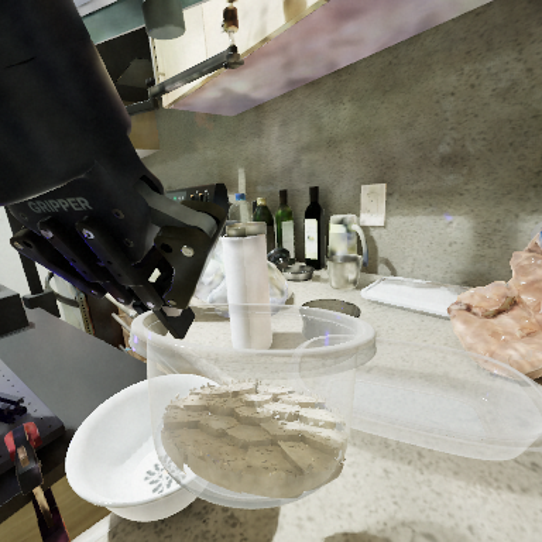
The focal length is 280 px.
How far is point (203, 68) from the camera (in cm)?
60.0
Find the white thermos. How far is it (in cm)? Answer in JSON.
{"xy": [249, 260], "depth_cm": 44.5}
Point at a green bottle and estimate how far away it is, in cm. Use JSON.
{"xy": [284, 225], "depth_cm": 99.4}
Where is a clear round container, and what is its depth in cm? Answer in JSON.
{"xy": [273, 442], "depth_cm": 11.5}
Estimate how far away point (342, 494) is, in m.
0.251
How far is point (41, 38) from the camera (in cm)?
7.9
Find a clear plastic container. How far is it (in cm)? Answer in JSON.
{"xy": [503, 400], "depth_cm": 31.9}
